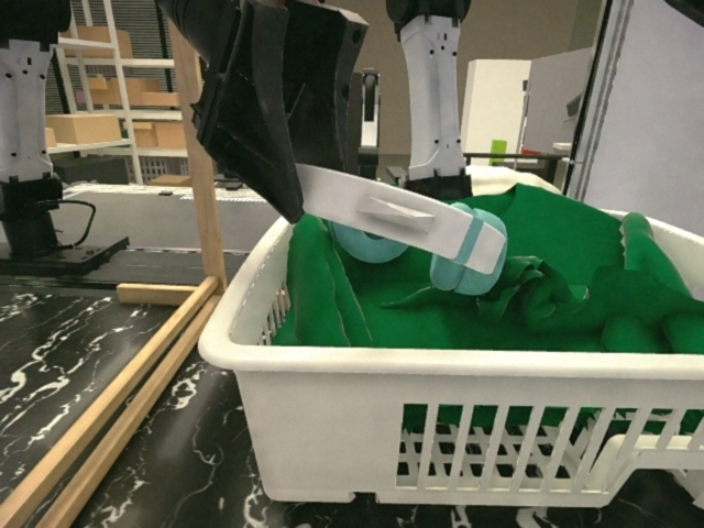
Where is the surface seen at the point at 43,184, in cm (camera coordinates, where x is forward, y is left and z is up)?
(58.7, 44.0, 11.4)

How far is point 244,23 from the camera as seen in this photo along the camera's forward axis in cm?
21.3

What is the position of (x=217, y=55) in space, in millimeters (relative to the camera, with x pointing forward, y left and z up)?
(244, 80, 124)

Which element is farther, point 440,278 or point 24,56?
point 24,56

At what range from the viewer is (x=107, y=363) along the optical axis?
43.8cm

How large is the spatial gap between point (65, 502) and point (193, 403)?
0.123 m

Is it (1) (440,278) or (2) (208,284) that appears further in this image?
(2) (208,284)

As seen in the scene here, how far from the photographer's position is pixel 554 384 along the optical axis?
0.742 feet

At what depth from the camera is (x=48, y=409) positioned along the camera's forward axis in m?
0.375

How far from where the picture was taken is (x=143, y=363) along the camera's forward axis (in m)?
0.366

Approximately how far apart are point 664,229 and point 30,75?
731 millimetres

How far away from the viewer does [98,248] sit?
2.201 ft

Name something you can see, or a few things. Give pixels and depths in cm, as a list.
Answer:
- white plastic basket (321, 397): 23.3 cm
- wooden rack (88, 420): 30.1 cm

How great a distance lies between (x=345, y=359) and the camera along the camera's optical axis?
20.6 centimetres

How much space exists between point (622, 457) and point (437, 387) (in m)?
0.131

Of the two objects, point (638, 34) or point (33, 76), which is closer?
point (33, 76)

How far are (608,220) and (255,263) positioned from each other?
37.6cm

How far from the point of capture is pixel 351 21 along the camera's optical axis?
0.828ft
